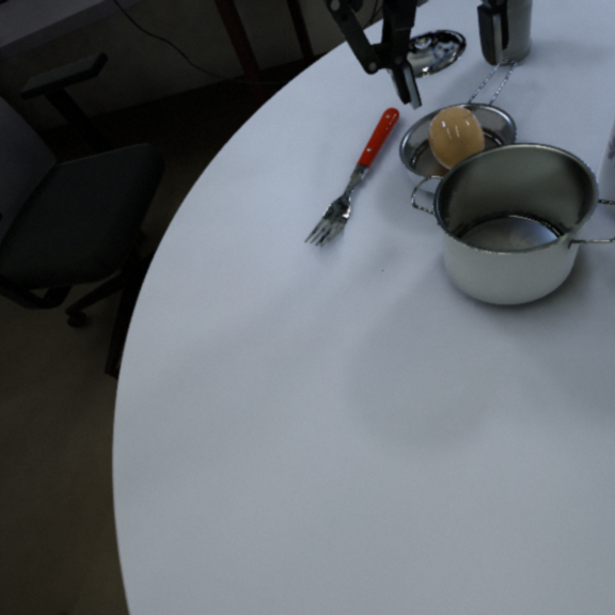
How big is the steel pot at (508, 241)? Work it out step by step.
True size ~ 10.7 cm
Edges: (490, 147), (561, 283)
Size in the image = sqrt((561 - 490)**2 + (283 - 147)**2) = 153 px
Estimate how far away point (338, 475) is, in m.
0.274
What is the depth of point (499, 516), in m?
0.233
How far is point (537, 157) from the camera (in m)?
0.280
